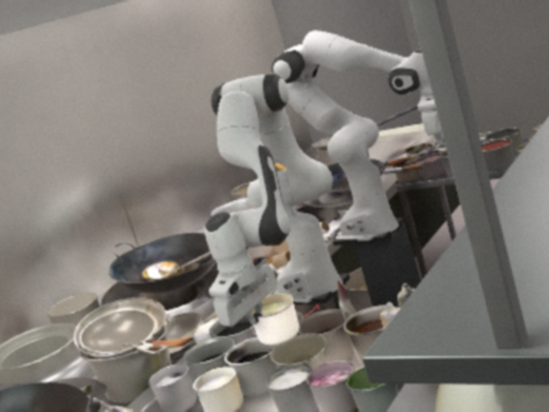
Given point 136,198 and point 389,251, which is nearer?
point 389,251

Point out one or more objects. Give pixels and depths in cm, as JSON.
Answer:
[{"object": "round metal strainer", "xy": [130, 324], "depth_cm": 270.5}, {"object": "black wok", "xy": [127, 262], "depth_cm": 323.1}]

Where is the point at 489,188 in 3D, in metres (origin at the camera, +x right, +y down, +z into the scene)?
(0.237, -0.020, 0.916)

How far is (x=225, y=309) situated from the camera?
199.5cm

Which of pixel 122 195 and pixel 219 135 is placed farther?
pixel 122 195

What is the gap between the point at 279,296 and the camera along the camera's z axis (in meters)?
2.185

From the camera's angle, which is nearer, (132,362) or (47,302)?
(132,362)

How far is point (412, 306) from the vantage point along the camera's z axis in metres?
1.144

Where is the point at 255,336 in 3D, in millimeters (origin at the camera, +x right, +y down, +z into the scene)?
(-58, 392, 2464)

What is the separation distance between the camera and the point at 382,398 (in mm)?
1940

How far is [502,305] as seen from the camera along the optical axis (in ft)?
3.077

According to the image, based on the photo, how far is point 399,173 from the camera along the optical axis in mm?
3852

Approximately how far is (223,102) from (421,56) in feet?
2.384

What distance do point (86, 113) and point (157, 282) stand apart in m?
1.075

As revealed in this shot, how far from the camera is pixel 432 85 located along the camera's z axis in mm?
881

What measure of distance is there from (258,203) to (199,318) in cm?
63.2

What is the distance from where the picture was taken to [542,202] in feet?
4.547

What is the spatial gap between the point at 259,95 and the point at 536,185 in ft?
2.995
